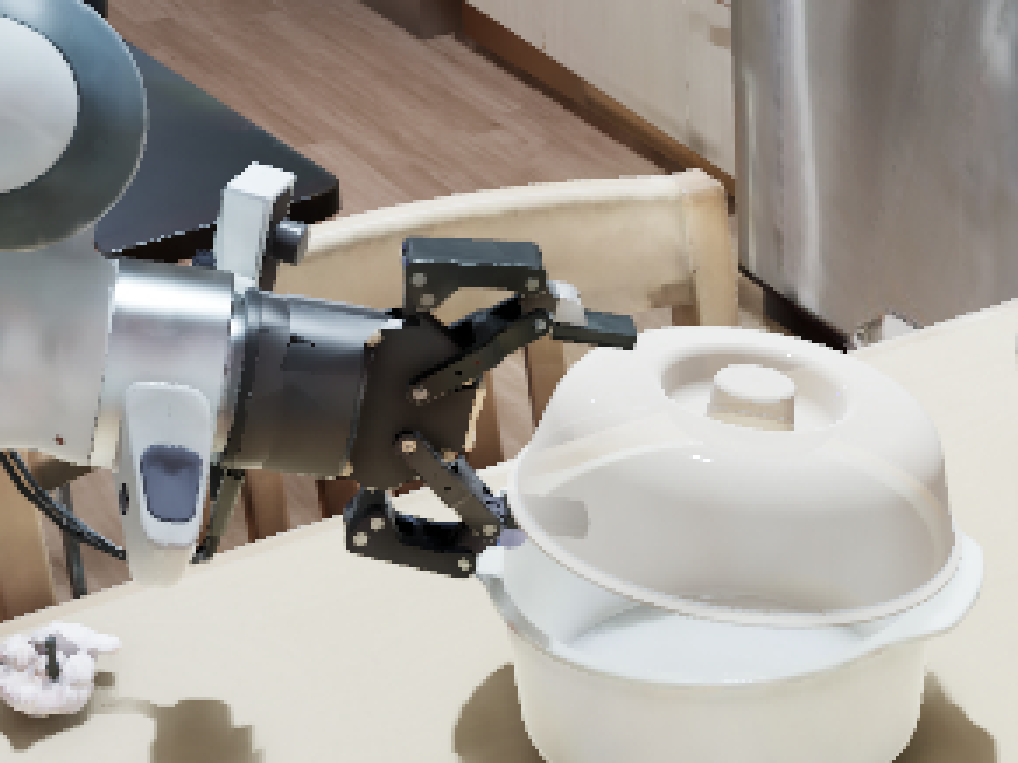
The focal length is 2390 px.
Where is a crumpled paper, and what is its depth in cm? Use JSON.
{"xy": [29, 698], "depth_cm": 109.2}
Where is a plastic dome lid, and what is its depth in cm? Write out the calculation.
Pixel: (655, 491)
Edges: (532, 442), (951, 512)
Apparent size = sqrt((951 - 532)^2 + (512 - 442)^2) = 425 px
Real size: about 18.5 cm
Distance from the camera = focal length * real size / apparent size = 2390 * 18.5 / 425 = 104.0 cm
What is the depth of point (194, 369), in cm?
95.1
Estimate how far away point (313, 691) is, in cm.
113.1
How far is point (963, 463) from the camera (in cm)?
131.2
